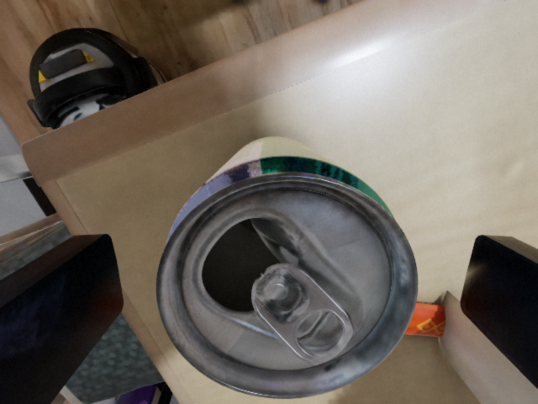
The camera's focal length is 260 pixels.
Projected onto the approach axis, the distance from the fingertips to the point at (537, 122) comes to 82 mm.
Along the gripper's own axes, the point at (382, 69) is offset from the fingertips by 54 mm right, 62 mm up and 81 mm forward.
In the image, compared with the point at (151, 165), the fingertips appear lower.
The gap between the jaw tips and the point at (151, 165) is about 109 mm.
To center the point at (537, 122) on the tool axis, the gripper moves 144 mm right and 36 mm up.
